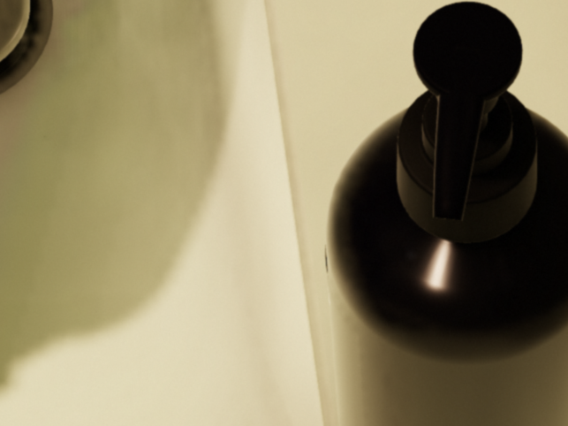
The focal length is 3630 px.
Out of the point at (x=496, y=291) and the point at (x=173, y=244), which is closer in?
the point at (x=496, y=291)
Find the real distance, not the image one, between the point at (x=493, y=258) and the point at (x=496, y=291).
~0.7cm
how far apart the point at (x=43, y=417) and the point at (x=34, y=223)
~6.5cm
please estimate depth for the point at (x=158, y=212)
~106.5cm
